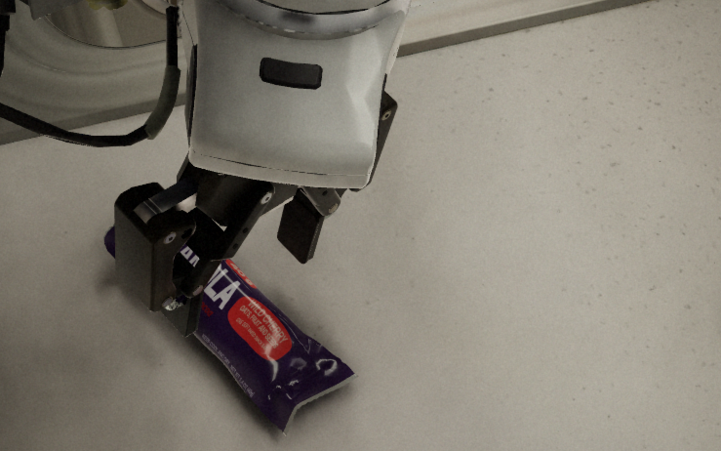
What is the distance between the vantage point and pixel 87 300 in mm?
684

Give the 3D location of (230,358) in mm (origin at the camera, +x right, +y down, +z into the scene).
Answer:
(-63, 65, 653)

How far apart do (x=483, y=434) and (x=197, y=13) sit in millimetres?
281

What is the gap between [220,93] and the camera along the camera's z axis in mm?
458

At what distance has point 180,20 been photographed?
0.504m

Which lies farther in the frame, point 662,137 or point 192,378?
point 662,137

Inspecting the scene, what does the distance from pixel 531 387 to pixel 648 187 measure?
0.470 ft

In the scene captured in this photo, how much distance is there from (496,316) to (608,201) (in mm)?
99

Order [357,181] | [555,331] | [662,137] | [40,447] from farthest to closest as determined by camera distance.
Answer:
[662,137]
[555,331]
[40,447]
[357,181]

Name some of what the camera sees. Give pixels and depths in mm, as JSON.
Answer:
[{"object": "purple granola bar", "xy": [252, 350], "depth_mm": 652}]

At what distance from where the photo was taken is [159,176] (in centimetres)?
72.7

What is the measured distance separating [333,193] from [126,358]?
0.449 feet

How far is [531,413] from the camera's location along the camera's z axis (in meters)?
0.661

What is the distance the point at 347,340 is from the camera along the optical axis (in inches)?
26.70

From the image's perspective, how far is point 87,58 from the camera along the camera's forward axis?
0.773 m

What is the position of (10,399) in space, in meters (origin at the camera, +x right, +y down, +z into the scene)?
(-0.171, 0.085, 0.652)

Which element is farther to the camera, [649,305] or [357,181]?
[649,305]

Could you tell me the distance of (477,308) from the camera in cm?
69.2
